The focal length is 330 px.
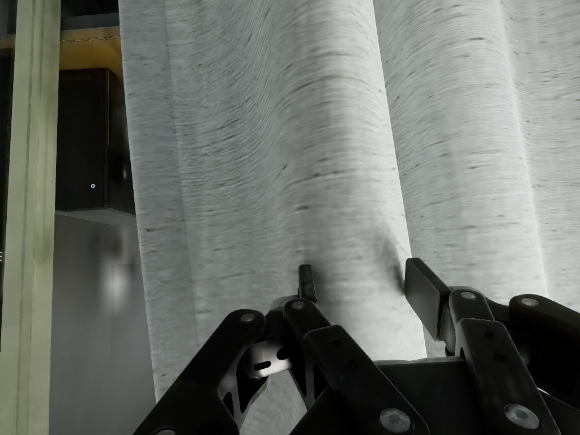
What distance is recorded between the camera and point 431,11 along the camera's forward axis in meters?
0.267

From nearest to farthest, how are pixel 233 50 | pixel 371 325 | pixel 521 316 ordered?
pixel 521 316
pixel 371 325
pixel 233 50

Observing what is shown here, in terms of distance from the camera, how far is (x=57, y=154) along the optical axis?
112.7 centimetres

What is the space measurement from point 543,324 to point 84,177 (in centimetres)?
128.2

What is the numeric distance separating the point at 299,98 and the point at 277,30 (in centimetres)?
4.6

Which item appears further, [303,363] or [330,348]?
[303,363]

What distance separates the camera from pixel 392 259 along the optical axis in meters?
0.161

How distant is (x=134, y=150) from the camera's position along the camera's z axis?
0.888 ft

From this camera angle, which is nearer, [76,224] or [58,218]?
[58,218]

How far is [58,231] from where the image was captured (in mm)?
1378

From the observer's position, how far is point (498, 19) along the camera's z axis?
27.3 cm

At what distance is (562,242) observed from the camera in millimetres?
285

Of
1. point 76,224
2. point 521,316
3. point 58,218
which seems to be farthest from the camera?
point 76,224

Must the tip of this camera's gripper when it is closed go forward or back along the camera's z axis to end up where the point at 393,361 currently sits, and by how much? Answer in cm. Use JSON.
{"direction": "back", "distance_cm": 7.4}

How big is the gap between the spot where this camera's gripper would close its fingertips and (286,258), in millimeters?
39

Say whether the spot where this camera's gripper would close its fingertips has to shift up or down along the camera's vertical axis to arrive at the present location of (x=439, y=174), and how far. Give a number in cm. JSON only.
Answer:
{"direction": "up", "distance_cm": 6.4}

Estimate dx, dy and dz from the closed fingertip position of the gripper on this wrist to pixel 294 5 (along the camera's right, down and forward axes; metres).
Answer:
(-0.031, -0.139, 0.002)

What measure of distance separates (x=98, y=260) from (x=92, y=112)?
31.96 inches

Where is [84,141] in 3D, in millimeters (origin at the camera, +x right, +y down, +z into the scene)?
(-699, -258, 1130)

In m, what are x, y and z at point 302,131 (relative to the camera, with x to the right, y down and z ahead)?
(0.006, -0.043, 0.165)

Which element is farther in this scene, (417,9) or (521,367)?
(417,9)

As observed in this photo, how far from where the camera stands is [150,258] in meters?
0.266

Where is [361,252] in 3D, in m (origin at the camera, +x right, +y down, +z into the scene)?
(0.033, 0.016, 0.153)

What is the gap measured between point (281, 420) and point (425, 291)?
0.144 m

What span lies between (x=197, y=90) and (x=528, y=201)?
0.894ft

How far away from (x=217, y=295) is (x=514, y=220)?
227 mm

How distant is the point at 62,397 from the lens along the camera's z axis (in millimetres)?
1341
